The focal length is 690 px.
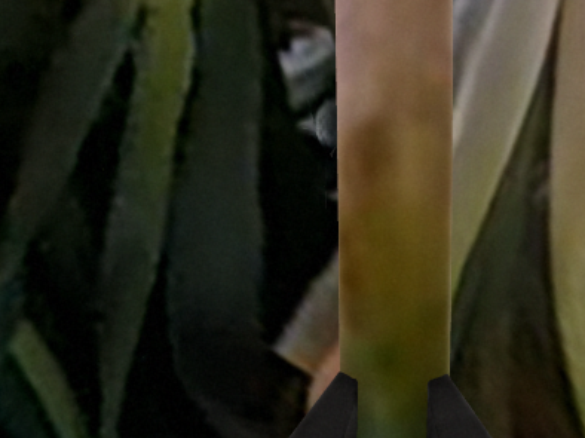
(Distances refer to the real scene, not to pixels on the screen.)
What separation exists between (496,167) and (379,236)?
0.104 meters

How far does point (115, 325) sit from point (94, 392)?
0.075 ft

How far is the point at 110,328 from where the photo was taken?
23.3cm

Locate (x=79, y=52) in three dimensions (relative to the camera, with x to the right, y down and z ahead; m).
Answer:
(-0.065, -0.051, 0.229)

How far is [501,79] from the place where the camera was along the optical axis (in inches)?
7.49

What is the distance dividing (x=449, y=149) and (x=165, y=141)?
0.146 metres

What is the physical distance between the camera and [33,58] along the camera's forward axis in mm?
226

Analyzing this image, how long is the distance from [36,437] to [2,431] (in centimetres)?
1.1

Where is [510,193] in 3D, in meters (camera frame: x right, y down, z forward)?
(0.064, -0.008, 0.198)

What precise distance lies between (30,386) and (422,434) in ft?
0.520

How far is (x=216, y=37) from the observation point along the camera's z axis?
0.785 feet

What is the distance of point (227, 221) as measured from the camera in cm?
23.7

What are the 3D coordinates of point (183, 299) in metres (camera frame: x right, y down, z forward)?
(-0.036, 0.027, 0.238)

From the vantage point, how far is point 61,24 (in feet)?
0.764

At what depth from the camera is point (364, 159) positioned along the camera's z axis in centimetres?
10.4

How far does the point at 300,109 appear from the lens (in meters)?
0.226

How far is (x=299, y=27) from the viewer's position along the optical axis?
23.8 centimetres

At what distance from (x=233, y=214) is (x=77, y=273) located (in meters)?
0.052
